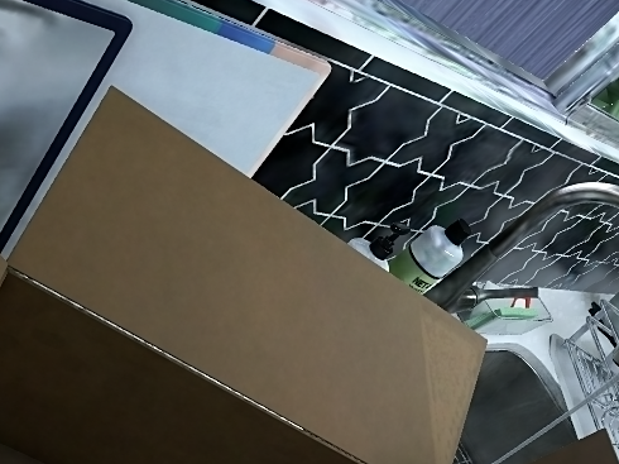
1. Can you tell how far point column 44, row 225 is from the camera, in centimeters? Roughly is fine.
52
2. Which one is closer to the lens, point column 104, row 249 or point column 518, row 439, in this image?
point column 104, row 249
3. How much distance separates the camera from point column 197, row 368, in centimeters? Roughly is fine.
56
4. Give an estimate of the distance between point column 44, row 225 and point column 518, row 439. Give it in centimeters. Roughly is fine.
116
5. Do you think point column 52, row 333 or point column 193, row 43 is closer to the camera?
point column 52, row 333
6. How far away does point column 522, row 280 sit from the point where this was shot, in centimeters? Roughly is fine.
159
